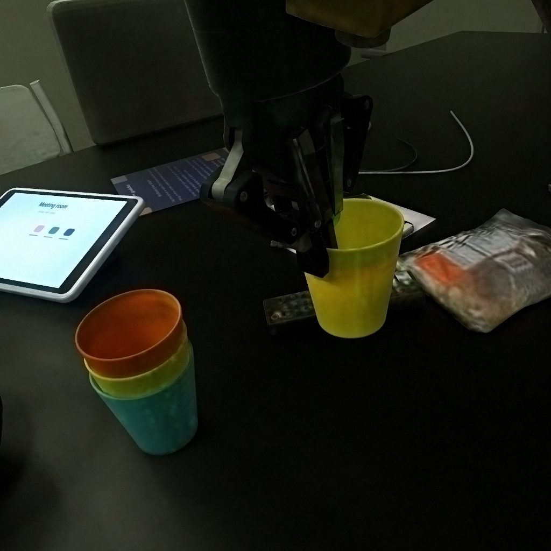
Between the orange cup at pixel <120, 323> and the tablet at pixel <56, 266>, which is further from where the shot was taken?
A) the orange cup B) the tablet
-> B) the tablet
Need to know the nearer one: the surface at <120, 544> or the surface at <162, 273>.
A) the surface at <120, 544> B) the surface at <162, 273>
-> A) the surface at <120, 544>
nearer the camera? the surface at <253, 148> or the teal cup at pixel <156, 412>
A) the teal cup at pixel <156, 412> B) the surface at <253, 148>
-> B) the surface at <253, 148>
How far does the camera sit from the surface at <479, 358>?
A) 100.0 cm B) 149.4 cm C) 66.9 cm D) 44.8 cm
-> D) 44.8 cm
How far away does the surface at <149, 10> sit from the point where this was shot?
A) 102.8 cm B) 53.8 cm
-> A) 102.8 cm
I want to know how far the surface at <479, 358> is from the orange cup at pixel <120, 323>.
A) 60.8 cm B) 114.3 cm C) 17.2 cm D) 32.4 cm
-> D) 32.4 cm
